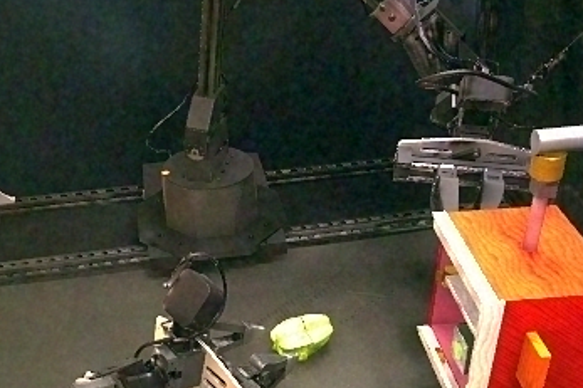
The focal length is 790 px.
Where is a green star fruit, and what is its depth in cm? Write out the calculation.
Position in the image: (293, 336)
Edge pixels: (275, 349), (307, 334)
Apparent size = √((307 - 275)² + (349 - 334)²) = 35 px
Real size ≈ 3.9 cm
Depth = focal length · real size / apparent size = 790 · 3.9 / 35 = 88.0 cm
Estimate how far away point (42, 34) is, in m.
1.08
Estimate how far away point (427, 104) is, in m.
1.22
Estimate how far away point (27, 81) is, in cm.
111.8
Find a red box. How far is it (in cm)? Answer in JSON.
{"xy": [568, 319], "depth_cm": 66.4}
